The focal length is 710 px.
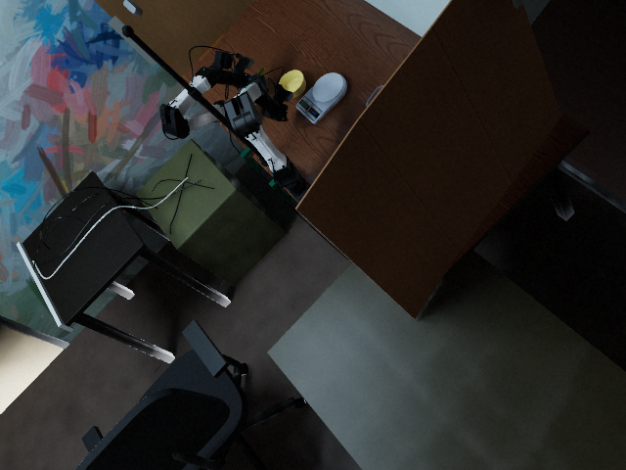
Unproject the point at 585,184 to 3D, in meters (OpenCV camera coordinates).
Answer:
(1.158, -0.214, 3.000)

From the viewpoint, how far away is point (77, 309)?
3049mm

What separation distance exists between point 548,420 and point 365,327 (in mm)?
660

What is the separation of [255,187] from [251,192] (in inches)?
1.36

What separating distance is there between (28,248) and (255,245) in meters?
1.086

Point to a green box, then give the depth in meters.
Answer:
[236, 235], 3.435 meters

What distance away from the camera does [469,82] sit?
1938mm

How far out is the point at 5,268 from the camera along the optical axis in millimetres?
3499

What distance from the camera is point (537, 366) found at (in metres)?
2.076

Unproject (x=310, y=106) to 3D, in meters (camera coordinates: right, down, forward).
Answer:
(-0.010, -0.526, 2.887)

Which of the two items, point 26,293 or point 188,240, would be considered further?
point 26,293

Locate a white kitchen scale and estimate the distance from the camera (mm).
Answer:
(330, 97), 2839 mm

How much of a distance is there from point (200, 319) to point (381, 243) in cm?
190.0

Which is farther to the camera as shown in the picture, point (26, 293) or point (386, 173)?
point (26, 293)

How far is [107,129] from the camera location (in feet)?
11.042

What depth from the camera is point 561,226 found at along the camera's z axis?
2.991 m

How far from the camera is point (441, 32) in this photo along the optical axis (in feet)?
5.786

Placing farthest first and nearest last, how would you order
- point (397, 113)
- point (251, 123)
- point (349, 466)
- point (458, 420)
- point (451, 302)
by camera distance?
point (349, 466) > point (251, 123) > point (451, 302) > point (458, 420) > point (397, 113)

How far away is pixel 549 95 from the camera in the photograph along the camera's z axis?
225.3 cm
